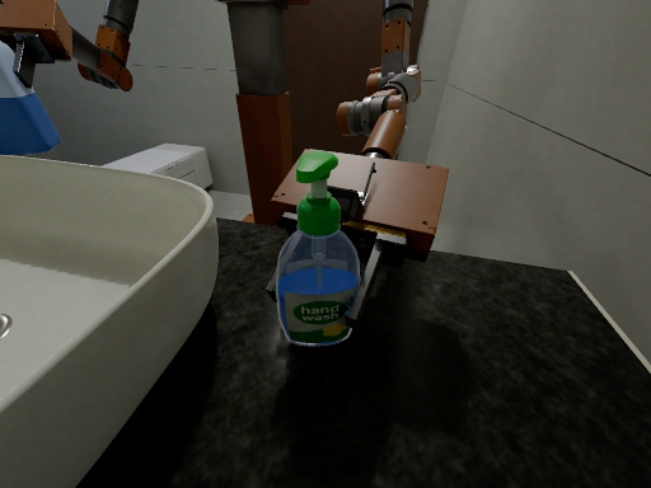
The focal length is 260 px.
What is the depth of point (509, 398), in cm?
23.6
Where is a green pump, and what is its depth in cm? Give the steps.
Location: (315, 215)
Edges: (318, 151), (318, 236)
Size in the image = 236 - 151 = 85 px
True size: about 5.1 cm
Depth = focal length * true size / size in the image = 260 * 5.1 / 85 = 15.6 cm
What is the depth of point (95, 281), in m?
0.31
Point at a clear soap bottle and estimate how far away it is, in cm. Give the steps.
Location: (309, 272)
Edges: (276, 284), (359, 284)
Size in the image = 359 - 276 = 83 px
True size: about 6.3 cm
Depth = focal length * true size / size in the image = 260 * 6.3 / 83 = 19.7 cm
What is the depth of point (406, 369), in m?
0.26
